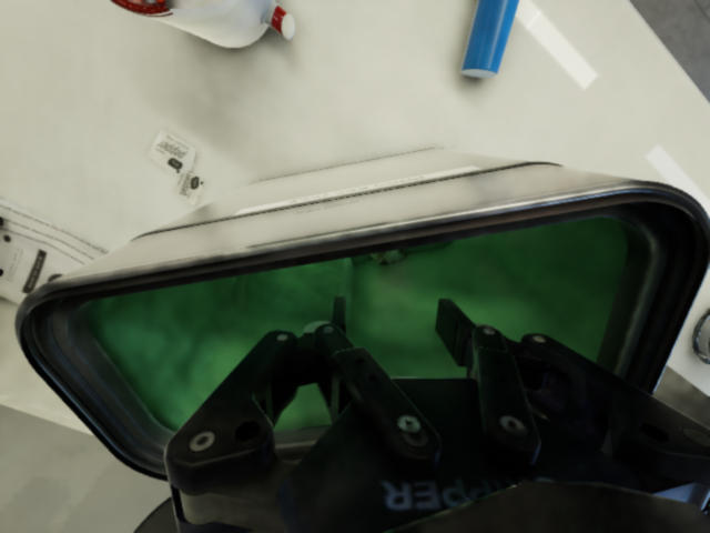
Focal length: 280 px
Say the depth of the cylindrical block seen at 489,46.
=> roughly 8.3 inches
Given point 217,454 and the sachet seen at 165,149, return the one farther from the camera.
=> the sachet seen at 165,149
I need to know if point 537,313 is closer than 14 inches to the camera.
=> yep
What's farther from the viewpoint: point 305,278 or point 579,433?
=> point 305,278
